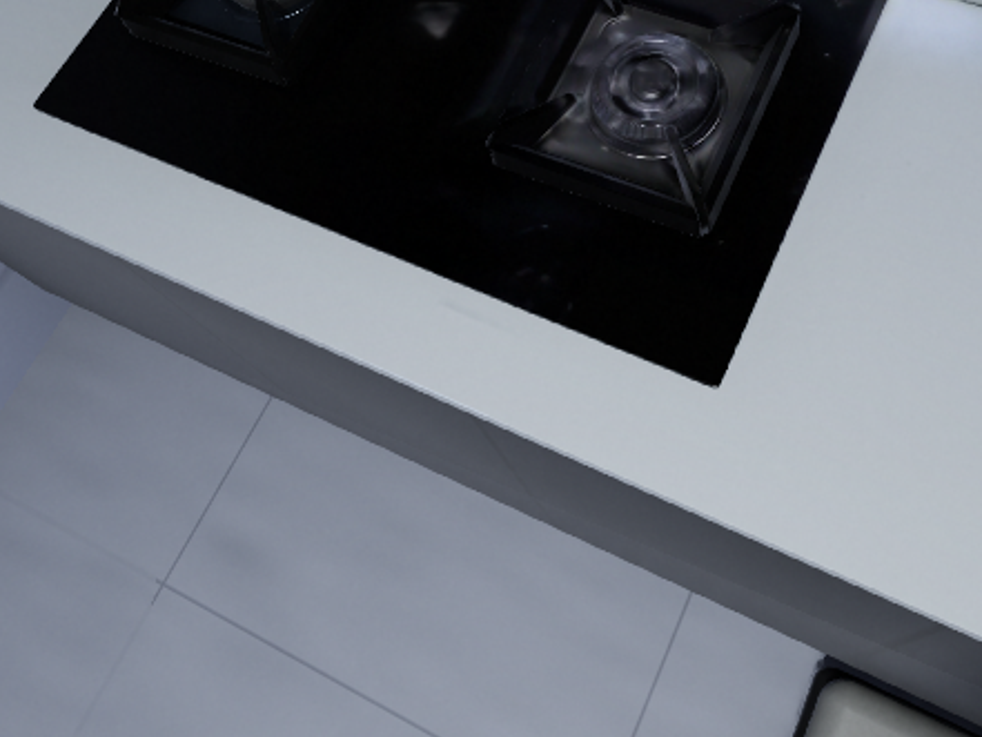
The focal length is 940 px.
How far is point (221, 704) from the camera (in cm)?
147.4
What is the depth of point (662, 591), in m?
1.454
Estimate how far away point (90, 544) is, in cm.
160.2
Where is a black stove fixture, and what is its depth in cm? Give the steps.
Position in the image: (755, 27)
Edge pixels: (543, 40), (754, 133)
Apparent size = sqrt((754 - 543)^2 + (133 - 40)^2) = 231 px
Physical size ≈ 21.8 cm
Depth = focal length * physical size / apparent size = 940 * 21.8 / 231 = 88.7 cm
